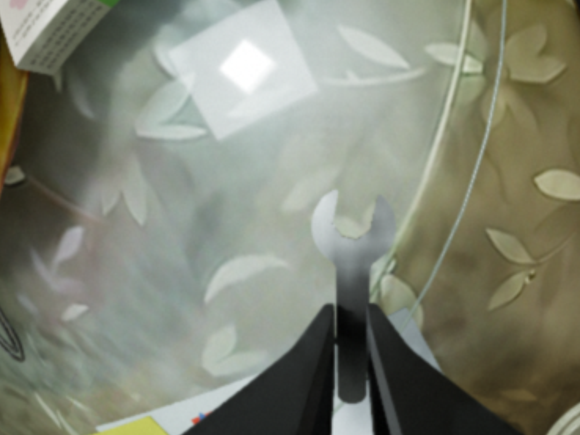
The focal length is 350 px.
**Find the real distance, not the image one, between point (3, 99) and the green white box near (41, 10).**
About 6.3 centimetres apart.

**What is the depth value of point (365, 318)?**
The depth is 11.0 centimetres.

**How far from the camera would you say point (60, 10) is?**
12.7 centimetres, roughly.

